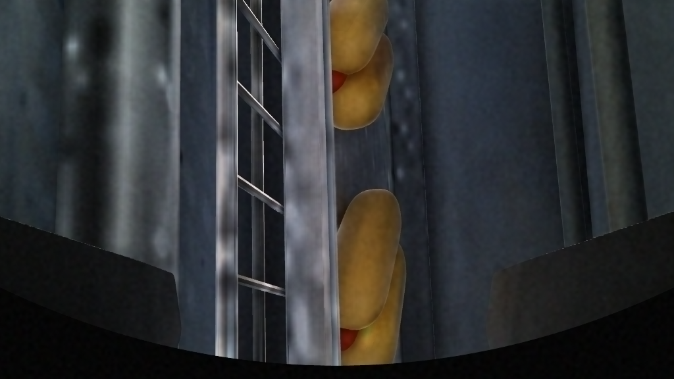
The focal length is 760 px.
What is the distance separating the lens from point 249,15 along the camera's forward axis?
16.0 centimetres

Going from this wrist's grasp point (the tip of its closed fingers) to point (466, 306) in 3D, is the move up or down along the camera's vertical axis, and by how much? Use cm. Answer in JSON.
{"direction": "down", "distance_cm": 4.0}

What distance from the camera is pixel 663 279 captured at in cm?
6.0

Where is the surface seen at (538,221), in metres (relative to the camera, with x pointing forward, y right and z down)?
(0.373, 0.098, 0.016)

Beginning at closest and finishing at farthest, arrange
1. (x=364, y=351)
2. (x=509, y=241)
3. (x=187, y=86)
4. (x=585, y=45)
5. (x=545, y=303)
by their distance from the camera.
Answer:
(x=545, y=303) < (x=364, y=351) < (x=187, y=86) < (x=585, y=45) < (x=509, y=241)

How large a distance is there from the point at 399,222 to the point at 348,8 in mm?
66

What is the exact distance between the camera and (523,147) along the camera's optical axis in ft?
1.251

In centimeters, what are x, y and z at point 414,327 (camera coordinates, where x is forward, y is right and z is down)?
(34.9, 3.5, 6.3)

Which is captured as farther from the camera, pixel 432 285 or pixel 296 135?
pixel 432 285

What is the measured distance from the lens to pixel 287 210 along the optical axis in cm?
17.0

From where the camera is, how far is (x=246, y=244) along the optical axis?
0.314 metres

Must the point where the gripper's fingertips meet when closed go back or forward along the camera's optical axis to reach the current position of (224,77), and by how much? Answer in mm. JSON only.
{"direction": "forward", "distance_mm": 26}

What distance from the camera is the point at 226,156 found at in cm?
14.1

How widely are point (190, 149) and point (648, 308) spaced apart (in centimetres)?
31.2

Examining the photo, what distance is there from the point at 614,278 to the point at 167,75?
16.0 cm

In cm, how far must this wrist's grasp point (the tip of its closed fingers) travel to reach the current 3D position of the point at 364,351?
7.3

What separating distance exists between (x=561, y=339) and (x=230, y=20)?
0.451 ft

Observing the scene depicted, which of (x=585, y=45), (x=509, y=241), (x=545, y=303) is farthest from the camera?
(x=509, y=241)

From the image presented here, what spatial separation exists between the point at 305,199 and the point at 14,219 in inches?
3.28

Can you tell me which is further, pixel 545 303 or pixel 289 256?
pixel 289 256

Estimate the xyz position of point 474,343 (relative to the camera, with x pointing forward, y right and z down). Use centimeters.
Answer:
(36.8, 6.6, 7.4)

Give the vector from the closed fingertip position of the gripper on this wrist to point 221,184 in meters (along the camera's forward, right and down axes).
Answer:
(0.022, -0.021, -0.018)

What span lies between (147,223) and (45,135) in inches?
1.86

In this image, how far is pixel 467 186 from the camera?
15.09 inches

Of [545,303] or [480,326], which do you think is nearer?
[545,303]

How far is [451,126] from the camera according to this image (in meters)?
0.391

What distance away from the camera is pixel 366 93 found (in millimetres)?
202
